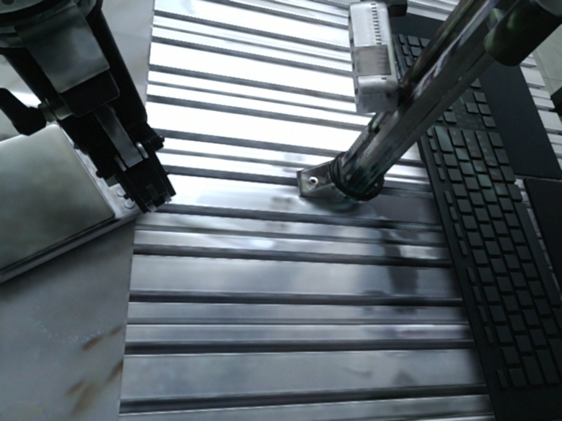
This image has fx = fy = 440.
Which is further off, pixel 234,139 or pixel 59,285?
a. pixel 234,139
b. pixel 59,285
a. pixel 234,139
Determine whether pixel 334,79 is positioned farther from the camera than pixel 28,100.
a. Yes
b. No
a. Yes
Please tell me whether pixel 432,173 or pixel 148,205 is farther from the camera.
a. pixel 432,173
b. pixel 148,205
a. pixel 432,173
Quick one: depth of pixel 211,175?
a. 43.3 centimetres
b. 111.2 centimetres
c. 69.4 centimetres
a. 43.3 centimetres
